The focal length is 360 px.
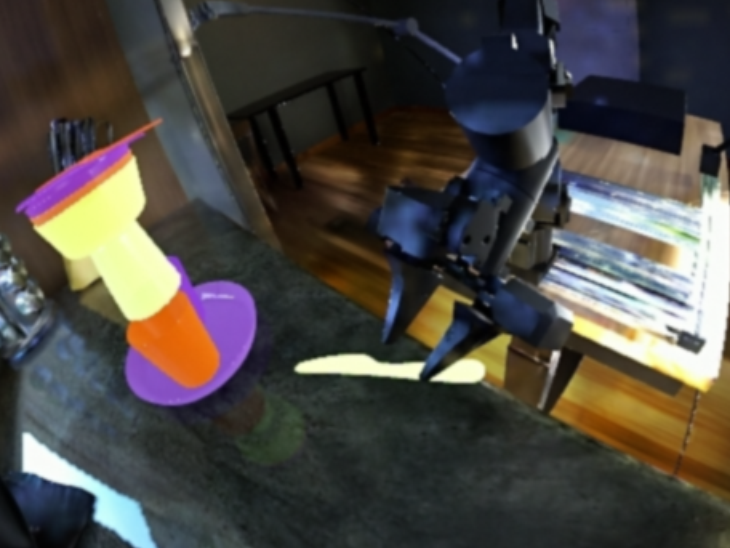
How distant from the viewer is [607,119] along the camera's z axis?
69.7 centimetres

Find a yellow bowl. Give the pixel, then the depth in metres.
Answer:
(63,231), 0.212 metres

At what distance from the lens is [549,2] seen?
0.307 meters

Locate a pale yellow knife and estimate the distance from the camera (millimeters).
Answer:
[341,362], 325 millimeters

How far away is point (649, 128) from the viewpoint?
2.034 feet

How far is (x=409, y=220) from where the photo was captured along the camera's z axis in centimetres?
20.1

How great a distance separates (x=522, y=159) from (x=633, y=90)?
997 millimetres

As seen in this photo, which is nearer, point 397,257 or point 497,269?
point 497,269

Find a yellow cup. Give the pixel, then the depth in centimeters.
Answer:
(143, 297), 29.2 centimeters

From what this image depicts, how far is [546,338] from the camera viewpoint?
0.186 meters

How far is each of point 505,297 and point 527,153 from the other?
0.085m

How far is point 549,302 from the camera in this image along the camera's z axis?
185 mm

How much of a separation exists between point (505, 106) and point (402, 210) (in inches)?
3.30

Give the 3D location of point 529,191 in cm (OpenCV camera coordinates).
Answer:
(11.5, -5.5, 22.5)

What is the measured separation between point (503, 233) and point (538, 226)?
19.8cm

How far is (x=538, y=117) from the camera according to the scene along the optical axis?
0.487ft

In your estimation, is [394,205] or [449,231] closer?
[449,231]

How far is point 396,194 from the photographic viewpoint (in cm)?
20.9

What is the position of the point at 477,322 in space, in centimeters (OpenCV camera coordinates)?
(7.0, 3.1, 21.2)

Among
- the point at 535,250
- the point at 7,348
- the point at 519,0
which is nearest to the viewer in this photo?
the point at 519,0

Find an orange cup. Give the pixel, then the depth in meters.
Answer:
(183,351), 0.297 meters
